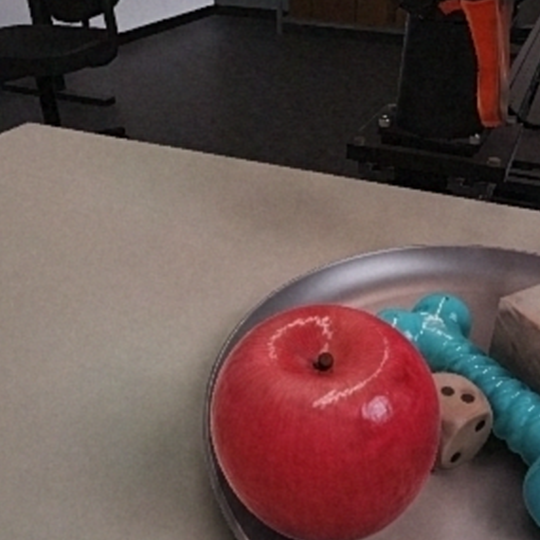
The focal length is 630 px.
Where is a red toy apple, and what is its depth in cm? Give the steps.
Pixel: (319, 378)
Endpoints: (242, 338), (410, 505)
Apparent size = √((410 − 242)² + (505 − 338)²) = 237 px
True size ≈ 7.6 cm
Distance = focal length × true size / apparent size = 630 × 7.6 / 237 = 20.2 cm
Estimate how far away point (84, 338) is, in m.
0.326
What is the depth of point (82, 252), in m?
0.398
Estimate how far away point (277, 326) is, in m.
0.216
